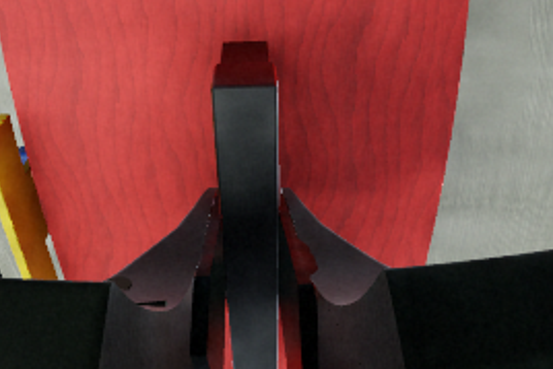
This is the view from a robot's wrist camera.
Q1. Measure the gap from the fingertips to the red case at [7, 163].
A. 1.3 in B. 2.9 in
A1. B. 2.9 in

